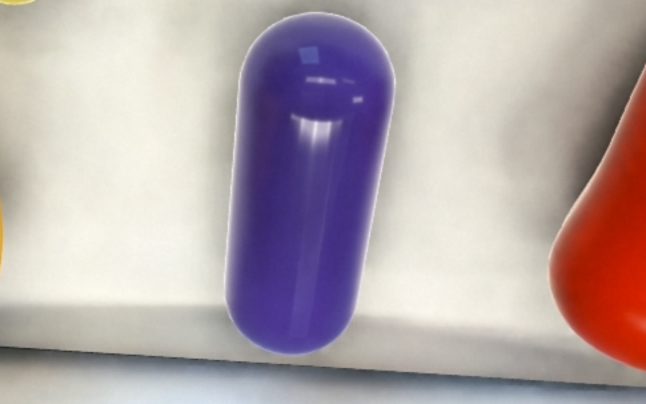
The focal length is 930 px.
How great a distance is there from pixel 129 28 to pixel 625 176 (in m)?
0.090

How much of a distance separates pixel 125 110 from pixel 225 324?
0.185ft

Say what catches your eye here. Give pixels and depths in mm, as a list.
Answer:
- purple toy eggplant [299, 62]: 150 mm

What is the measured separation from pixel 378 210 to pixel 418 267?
0.058ft

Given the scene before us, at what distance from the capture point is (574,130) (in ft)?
0.610

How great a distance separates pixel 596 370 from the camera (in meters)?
0.221

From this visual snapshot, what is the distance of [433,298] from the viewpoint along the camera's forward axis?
0.679 feet

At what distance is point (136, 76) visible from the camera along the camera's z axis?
17.4cm

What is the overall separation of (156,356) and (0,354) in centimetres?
3.6

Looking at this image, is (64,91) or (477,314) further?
(477,314)

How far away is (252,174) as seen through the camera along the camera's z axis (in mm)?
160

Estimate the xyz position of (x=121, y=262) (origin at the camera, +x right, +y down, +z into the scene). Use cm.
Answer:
(-4.3, 1.3, 19.7)

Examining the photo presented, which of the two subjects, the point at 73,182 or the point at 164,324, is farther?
the point at 164,324

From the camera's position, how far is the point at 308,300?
17.0cm

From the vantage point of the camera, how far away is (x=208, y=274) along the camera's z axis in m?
0.200

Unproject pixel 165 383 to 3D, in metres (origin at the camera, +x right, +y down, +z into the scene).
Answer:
(-0.036, 0.041, 0.209)

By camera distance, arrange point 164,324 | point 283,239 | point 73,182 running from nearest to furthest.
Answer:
point 283,239
point 73,182
point 164,324

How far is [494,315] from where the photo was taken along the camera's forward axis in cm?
21.1
